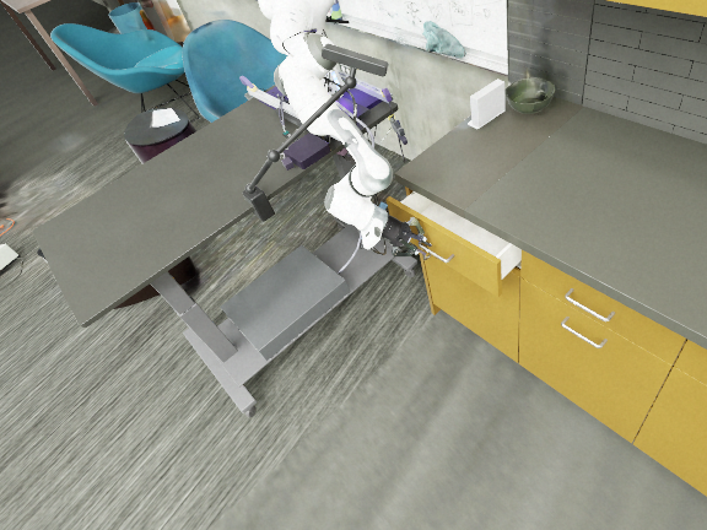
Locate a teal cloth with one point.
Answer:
(443, 39)

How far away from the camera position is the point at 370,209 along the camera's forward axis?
138.5 centimetres

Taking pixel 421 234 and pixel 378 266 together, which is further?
pixel 378 266

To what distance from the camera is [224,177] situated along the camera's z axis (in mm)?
1673

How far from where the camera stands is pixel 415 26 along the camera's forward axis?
7.103 ft

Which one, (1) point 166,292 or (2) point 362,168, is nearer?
(2) point 362,168

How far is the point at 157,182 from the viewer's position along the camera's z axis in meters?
1.755

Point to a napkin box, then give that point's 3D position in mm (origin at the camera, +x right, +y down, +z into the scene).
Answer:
[484,107], at (439, -529, 1571)

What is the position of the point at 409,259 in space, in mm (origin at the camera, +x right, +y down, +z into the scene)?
(270, -26, 2272)

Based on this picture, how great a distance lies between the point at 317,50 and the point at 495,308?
1.023 metres

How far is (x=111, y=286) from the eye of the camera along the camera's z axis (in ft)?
4.755

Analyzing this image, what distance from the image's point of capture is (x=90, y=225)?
1.682m

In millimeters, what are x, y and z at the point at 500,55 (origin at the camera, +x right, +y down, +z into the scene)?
(593, -845, 1887)

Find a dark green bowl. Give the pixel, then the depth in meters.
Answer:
(527, 90), 1.651 meters

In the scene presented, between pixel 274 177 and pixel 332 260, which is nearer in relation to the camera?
pixel 274 177

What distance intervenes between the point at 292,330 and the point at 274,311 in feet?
0.419

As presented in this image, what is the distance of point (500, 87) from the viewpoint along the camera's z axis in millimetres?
1565

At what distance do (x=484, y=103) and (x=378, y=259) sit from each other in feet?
3.145

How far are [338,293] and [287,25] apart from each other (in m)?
1.133

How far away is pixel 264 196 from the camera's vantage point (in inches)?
59.81
